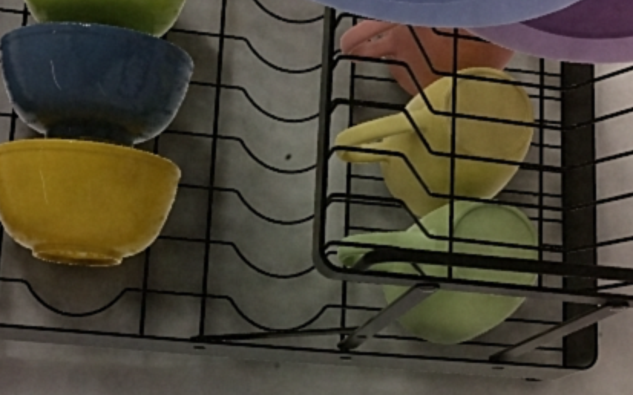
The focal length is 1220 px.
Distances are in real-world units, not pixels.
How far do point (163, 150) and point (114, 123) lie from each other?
0.328 feet

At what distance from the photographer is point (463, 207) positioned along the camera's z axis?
2.302 ft

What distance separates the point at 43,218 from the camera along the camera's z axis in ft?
2.230

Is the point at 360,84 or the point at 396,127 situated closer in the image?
the point at 396,127

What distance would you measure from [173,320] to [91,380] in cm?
6.4

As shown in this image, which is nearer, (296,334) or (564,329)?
(564,329)

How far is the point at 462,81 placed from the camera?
72.2cm

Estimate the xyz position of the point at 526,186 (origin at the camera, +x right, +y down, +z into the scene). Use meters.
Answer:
(0.147, -0.008, 0.853)

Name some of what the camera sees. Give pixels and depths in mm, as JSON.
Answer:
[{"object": "yellow orange bowl", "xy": [88, 222], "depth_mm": 680}, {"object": "dark blue bowl", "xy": [109, 104], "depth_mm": 700}]

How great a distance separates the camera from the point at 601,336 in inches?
32.85

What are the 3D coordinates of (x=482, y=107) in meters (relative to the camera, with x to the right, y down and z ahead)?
(0.097, -0.053, 0.720)

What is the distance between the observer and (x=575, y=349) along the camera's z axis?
78.7 cm

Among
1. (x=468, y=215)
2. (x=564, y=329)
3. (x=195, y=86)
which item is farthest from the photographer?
(x=195, y=86)

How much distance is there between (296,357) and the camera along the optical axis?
0.746m

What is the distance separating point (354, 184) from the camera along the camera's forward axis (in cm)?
83.0

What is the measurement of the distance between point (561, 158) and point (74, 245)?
341 mm

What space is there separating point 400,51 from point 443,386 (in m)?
0.222

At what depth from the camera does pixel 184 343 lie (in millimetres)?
715
